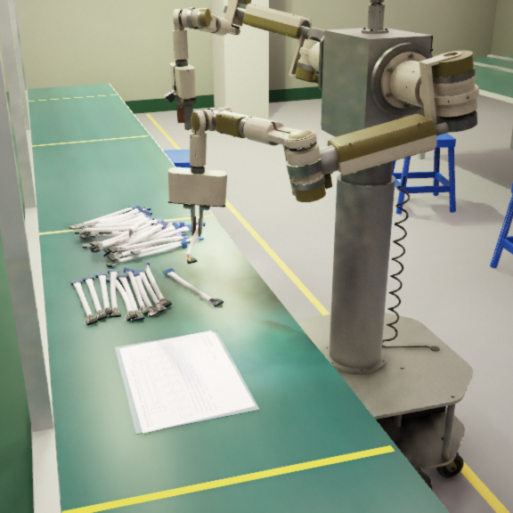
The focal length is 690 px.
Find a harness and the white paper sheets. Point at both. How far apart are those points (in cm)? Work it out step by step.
Harness: pixel (128, 258), depth ≈ 190.5 cm
White paper sheets: pixel (206, 379), depth ≈ 135.1 cm
Offset in the image plane ≈ 31.8 cm
Depth offset = 190.5 - 135.1 = 55.4 cm
Straight-line distance = sqrt(offset in the image plane^2 + depth offset^2) = sqrt(31.8^2 + 55.4^2) = 63.9 cm
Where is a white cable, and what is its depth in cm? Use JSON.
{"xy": [163, 224], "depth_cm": 203.2}
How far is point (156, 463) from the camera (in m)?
1.135
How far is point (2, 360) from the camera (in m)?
1.465
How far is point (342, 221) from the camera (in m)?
1.913
